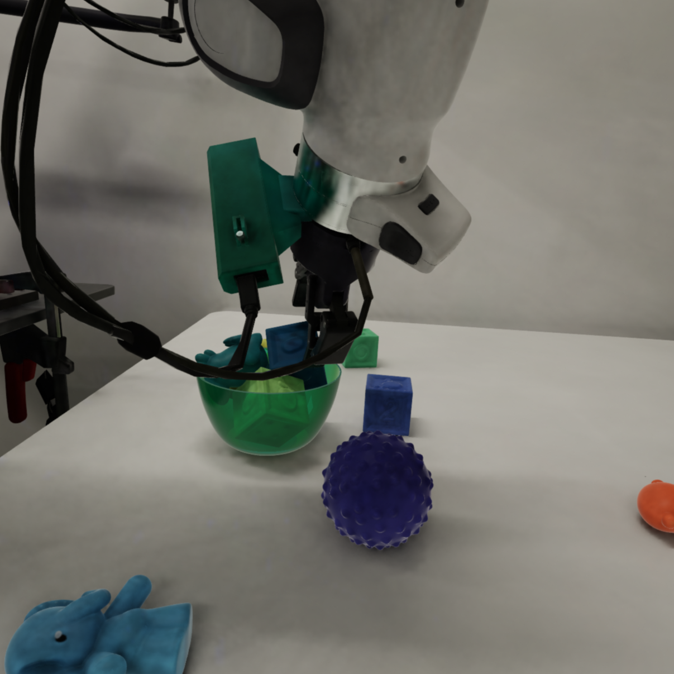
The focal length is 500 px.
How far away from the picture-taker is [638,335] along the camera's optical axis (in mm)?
1157

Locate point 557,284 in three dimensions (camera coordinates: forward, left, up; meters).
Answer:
(1.137, -0.500, 0.119)

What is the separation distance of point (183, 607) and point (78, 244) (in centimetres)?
109.4

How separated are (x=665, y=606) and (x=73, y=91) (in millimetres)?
1303

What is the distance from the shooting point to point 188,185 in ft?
3.688

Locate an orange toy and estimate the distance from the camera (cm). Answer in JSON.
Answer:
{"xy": [663, 504], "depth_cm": 40.8}

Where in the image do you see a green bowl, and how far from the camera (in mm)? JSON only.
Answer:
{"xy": [297, 426], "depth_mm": 474}

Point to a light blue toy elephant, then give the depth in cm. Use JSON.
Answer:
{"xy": [76, 641], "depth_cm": 25.1}

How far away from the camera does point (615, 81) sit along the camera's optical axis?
3.376ft

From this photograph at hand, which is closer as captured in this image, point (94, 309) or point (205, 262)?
point (94, 309)

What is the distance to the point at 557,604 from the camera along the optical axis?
33.4 cm

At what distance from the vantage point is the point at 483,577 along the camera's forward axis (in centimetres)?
35.5

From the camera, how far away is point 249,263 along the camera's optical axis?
312 mm

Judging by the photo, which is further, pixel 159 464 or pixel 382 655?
pixel 159 464

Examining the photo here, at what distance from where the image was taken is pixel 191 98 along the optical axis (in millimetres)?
1078

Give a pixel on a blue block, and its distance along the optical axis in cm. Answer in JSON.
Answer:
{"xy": [382, 393], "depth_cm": 56.3}

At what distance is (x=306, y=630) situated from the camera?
301 millimetres

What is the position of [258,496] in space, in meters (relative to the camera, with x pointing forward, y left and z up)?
(0.438, 0.069, -0.140)

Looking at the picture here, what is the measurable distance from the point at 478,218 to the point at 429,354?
0.382 meters

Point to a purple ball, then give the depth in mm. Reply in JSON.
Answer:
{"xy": [387, 510], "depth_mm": 342}

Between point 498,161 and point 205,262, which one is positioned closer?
point 498,161

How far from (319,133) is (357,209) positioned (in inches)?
2.04
